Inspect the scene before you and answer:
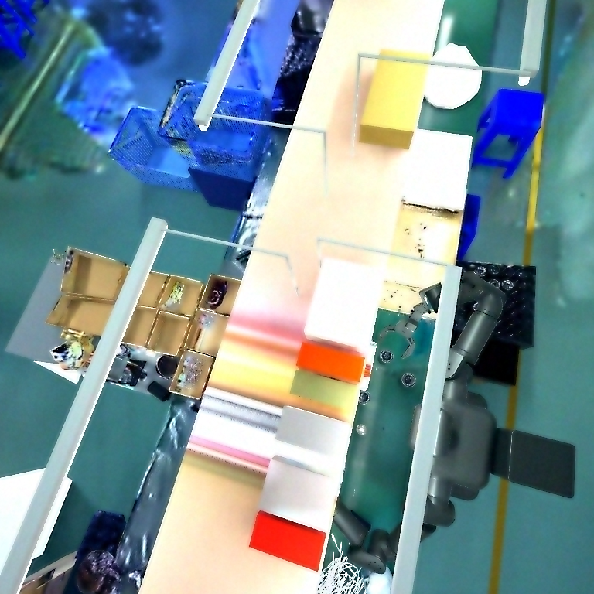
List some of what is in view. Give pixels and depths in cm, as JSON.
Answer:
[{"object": "white box", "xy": [334, 315], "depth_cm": 116.0}]

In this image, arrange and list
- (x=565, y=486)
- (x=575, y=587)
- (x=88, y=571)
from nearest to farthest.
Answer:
(x=565, y=486) < (x=88, y=571) < (x=575, y=587)

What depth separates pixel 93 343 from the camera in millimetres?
1918

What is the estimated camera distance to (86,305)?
1985 millimetres

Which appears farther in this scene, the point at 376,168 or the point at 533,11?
the point at 376,168

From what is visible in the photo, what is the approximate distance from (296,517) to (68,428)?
66.4cm

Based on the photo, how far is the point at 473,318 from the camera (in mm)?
1255

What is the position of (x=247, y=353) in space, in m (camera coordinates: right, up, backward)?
(-0.178, -0.203, -1.286)

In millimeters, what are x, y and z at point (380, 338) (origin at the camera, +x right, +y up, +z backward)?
(381, -190, -1628)

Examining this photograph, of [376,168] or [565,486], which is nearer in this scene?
[565,486]

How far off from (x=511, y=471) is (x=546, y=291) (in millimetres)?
1924

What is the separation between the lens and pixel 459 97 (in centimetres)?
208.8

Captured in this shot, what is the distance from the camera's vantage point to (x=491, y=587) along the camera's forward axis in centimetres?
203.9

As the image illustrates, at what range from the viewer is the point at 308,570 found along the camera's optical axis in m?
1.07

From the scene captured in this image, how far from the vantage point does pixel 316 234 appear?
1.40 m

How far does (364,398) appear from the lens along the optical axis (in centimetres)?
160.9

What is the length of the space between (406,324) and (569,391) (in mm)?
1630

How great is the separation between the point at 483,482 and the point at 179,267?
2445 mm
